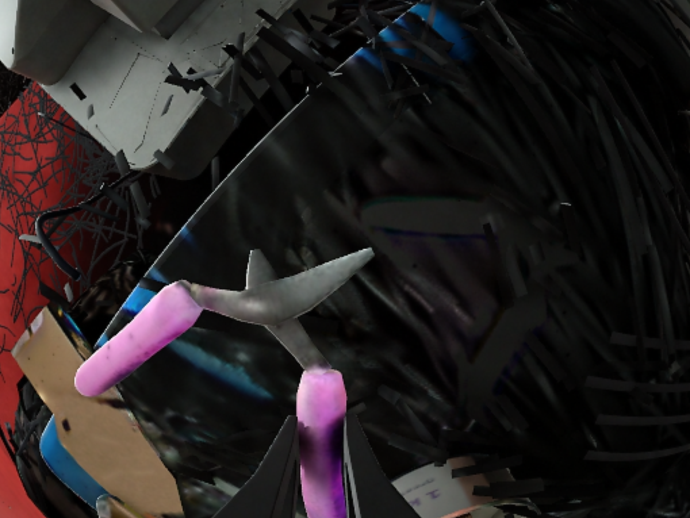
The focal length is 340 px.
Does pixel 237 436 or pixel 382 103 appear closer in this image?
pixel 382 103

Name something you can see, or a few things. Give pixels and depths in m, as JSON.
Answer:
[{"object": "pink handled pliers", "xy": [265, 290], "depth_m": 0.100}, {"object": "strip", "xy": [650, 172], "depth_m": 0.167}, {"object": "beige cardboard sheet", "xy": [99, 441], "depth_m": 0.207}]

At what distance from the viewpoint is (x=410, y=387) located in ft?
0.733

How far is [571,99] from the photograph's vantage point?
0.179m

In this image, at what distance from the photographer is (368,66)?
19.0cm

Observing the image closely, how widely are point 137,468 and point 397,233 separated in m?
0.287

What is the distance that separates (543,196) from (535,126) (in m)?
0.045

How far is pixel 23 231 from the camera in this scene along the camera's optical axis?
0.622m

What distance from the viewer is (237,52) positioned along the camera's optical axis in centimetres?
18.3

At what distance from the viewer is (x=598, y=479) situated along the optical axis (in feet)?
0.637

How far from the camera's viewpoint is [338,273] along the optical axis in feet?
0.331

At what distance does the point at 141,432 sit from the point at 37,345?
116mm

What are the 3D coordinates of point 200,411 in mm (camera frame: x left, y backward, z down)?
(104, -213, 113)

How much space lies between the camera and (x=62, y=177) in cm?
61.8

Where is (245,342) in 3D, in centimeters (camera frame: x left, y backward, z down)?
(6.4, -20.8, 5.5)

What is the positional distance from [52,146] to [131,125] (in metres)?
0.496

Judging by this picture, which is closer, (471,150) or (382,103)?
(471,150)

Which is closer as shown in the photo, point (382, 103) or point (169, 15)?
point (382, 103)
